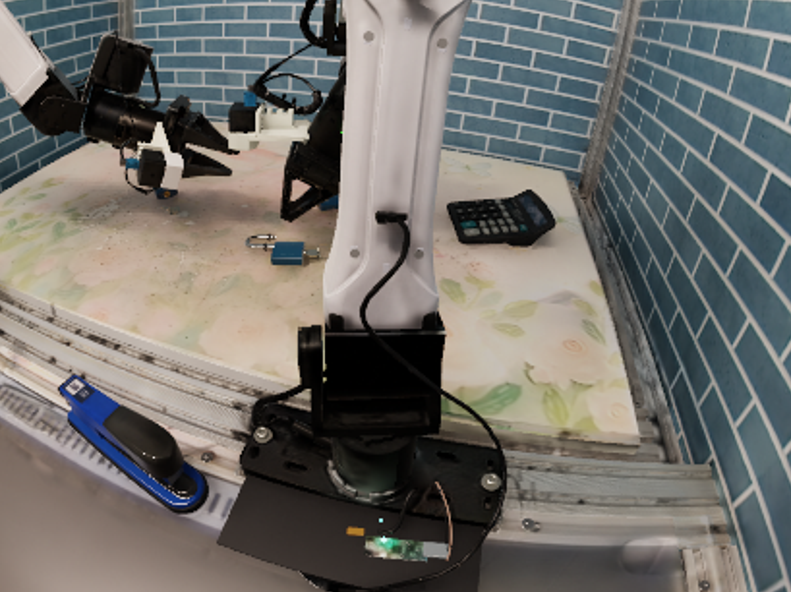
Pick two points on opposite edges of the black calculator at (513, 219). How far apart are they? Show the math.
Actual size ≈ 14.7 cm
Edge pixels: (454, 229), (552, 214)
Size in pixels = √((552 − 454)² + (229 − 214)²) = 99 px
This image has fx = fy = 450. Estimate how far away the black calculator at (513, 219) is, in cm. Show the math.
Distance = focal length × actual size / size in pixels = 450 × 14.7 / 99 = 66.8 cm
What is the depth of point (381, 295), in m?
0.23
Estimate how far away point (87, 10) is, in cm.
73.5
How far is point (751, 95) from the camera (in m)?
0.37
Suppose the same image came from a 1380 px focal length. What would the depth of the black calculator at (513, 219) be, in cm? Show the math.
Distance = focal length × actual size / size in pixels = 1380 × 14.7 / 99 = 204.9 cm
